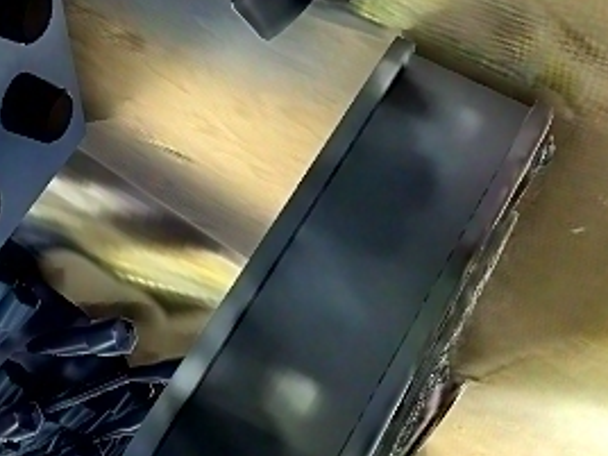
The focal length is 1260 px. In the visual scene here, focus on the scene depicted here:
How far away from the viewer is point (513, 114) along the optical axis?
0.870 feet

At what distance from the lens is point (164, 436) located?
0.214 meters

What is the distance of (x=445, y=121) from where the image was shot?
261mm

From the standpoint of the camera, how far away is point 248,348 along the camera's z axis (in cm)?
22.6

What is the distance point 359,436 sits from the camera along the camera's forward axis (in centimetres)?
21.8

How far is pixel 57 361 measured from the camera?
0.433 m

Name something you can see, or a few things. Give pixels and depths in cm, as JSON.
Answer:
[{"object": "black rectangular box", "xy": [284, 409], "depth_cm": 22.0}, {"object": "cable sheaf", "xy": [21, 343], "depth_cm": 43.0}]

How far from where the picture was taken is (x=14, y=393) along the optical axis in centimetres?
42.6

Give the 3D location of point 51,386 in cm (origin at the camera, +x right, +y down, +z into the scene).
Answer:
(-8.9, 5.5, 43.5)

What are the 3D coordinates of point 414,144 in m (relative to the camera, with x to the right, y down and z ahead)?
(0.022, -0.017, 0.257)

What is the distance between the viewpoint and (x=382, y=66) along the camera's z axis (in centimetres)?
26.5
